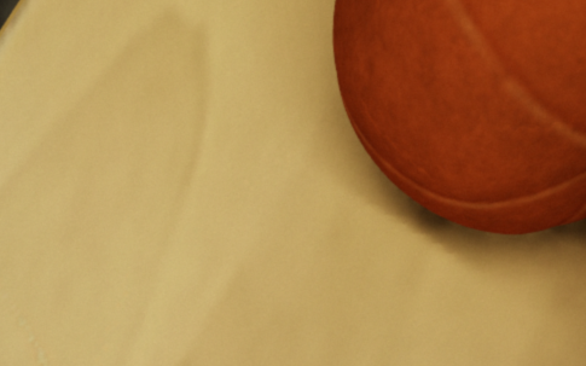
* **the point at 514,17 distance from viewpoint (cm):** 32
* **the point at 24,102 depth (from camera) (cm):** 41
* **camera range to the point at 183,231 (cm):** 40
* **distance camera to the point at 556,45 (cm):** 32
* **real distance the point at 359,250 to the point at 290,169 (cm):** 2
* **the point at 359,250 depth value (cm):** 39
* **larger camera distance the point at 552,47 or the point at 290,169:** point at 290,169
